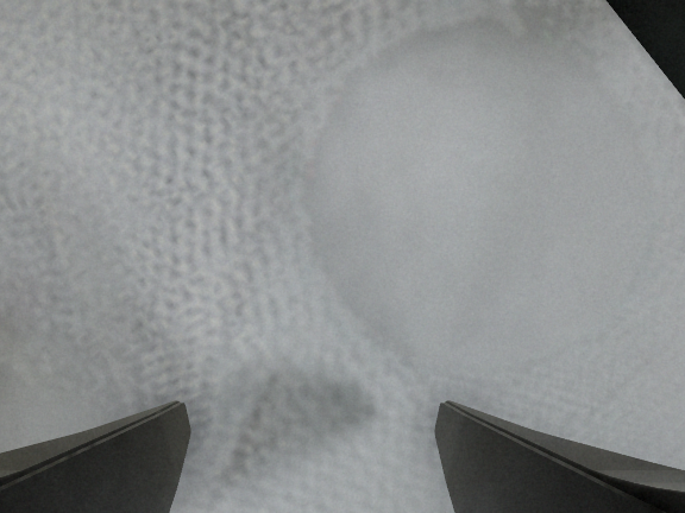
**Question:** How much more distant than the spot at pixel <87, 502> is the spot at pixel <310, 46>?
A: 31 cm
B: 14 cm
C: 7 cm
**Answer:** C: 7 cm

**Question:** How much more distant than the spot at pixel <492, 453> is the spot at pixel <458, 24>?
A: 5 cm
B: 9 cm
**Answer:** A: 5 cm

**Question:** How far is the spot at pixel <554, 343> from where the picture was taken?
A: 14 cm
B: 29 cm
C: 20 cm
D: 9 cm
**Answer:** A: 14 cm

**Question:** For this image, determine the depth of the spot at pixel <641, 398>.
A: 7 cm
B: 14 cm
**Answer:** B: 14 cm

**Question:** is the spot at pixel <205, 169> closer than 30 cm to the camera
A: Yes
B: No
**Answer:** A: Yes

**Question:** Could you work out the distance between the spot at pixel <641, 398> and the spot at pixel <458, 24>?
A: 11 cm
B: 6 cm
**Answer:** A: 11 cm

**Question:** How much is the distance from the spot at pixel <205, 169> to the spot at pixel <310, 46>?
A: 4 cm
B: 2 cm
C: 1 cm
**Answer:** A: 4 cm

